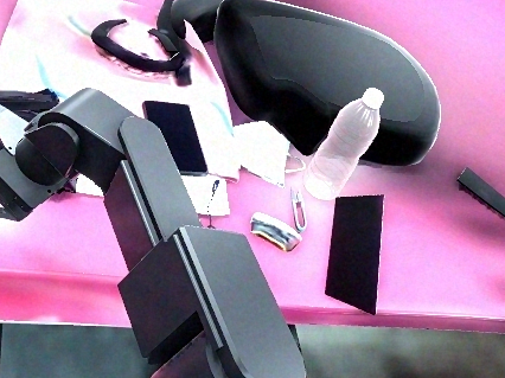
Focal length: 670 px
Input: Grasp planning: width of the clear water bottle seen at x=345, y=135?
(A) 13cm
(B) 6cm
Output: (B) 6cm
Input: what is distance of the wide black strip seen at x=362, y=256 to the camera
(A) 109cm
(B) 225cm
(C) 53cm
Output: (A) 109cm
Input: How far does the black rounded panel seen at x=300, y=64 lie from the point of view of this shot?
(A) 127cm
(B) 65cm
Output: (A) 127cm
